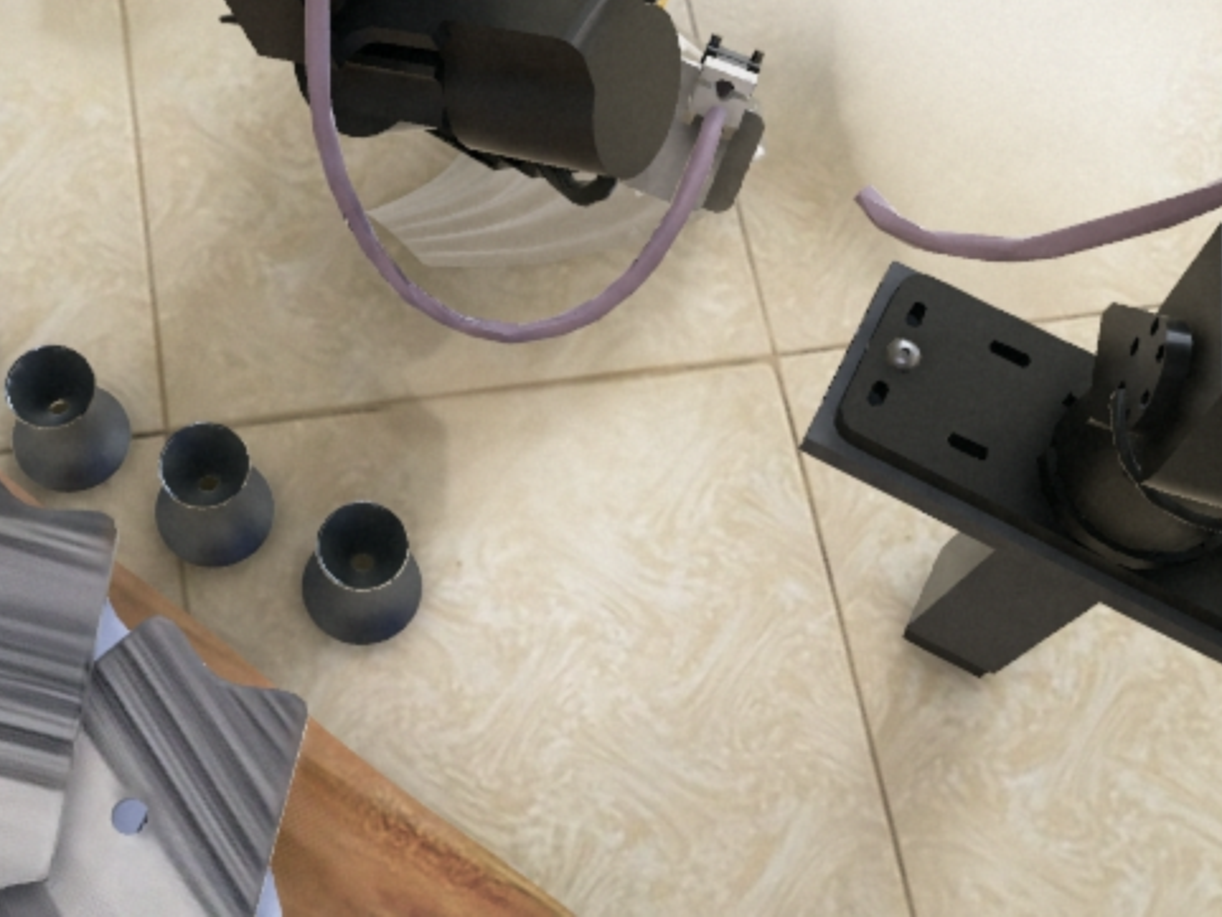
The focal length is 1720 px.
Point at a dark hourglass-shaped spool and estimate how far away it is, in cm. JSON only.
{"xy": [346, 618], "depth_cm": 75.0}
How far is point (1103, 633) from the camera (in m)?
0.775
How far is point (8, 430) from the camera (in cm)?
78.7
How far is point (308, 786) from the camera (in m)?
0.627
